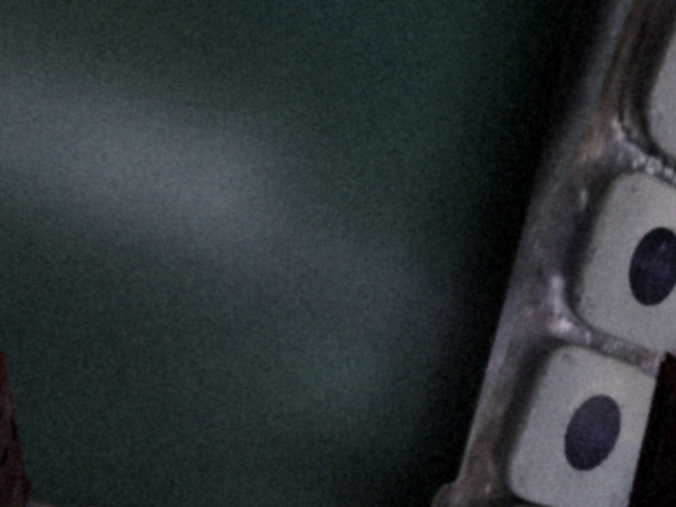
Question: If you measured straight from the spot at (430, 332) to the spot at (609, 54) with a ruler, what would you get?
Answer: 7.6 cm.

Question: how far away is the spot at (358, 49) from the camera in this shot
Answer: 25.1 cm.

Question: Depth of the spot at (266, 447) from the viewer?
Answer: 25.9 cm.

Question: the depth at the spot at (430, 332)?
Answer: 28.2 cm.

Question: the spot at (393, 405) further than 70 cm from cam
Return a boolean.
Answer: False

